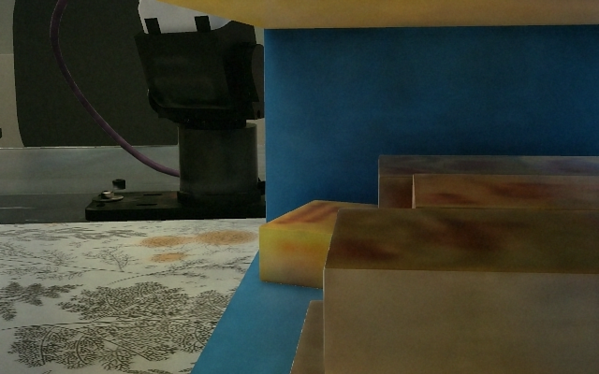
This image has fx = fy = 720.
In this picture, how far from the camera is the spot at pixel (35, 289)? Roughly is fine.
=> 15 inches.
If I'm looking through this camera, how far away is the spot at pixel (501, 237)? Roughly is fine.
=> 7 inches.
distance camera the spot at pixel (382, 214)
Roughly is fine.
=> 9 inches.
